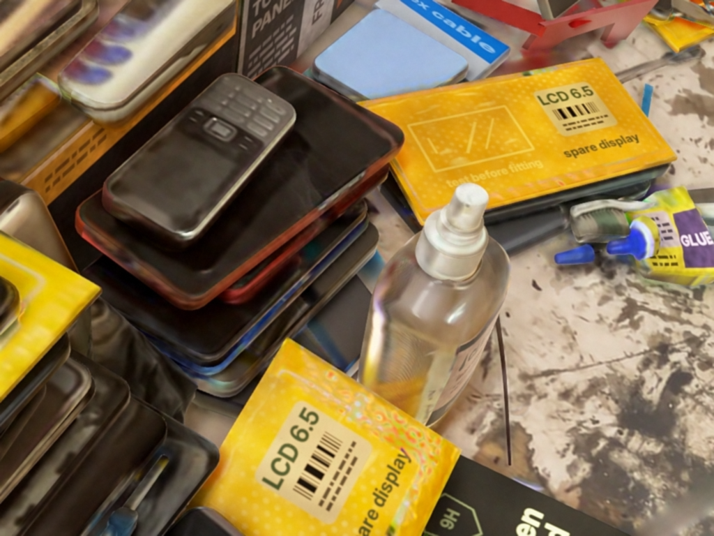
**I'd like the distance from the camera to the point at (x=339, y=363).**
That's 524 mm.

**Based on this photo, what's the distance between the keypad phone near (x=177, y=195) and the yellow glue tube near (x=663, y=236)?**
About 268 mm.

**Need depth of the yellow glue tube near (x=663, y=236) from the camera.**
I'd say 600 mm.

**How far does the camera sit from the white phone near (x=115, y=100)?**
I'd say 468 mm.

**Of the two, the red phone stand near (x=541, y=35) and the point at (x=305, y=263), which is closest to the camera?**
The point at (x=305, y=263) is closer.

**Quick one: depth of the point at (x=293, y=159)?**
537 mm from the camera.

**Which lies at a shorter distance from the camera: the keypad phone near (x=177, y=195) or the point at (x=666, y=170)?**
Pretty sure it's the keypad phone near (x=177, y=195).

